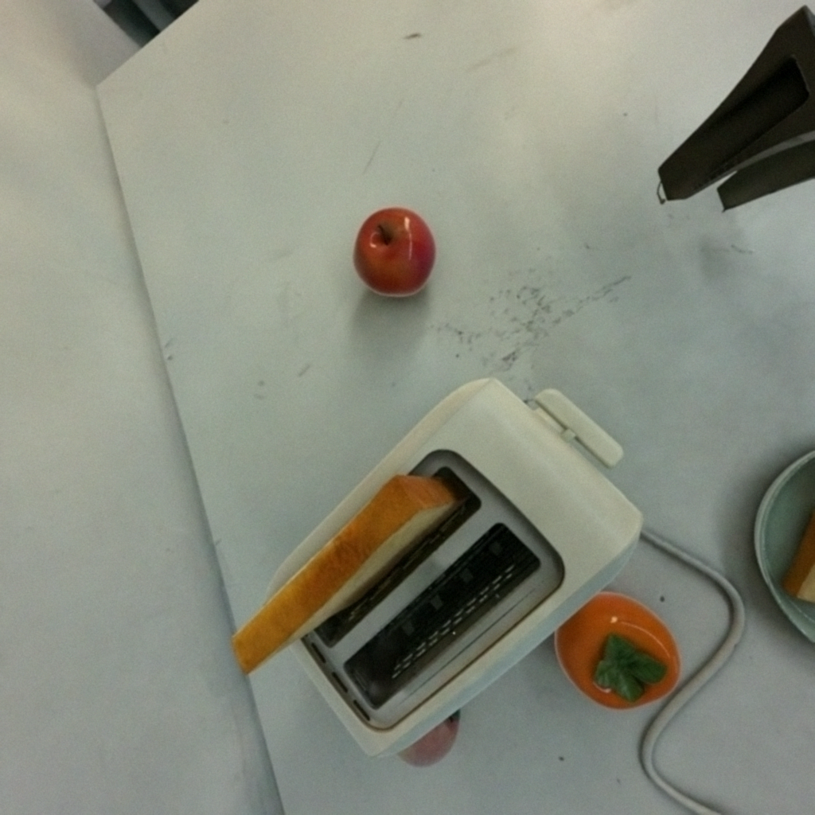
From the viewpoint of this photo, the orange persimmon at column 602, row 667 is 25.5cm away.
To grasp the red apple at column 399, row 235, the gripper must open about 7.7cm.
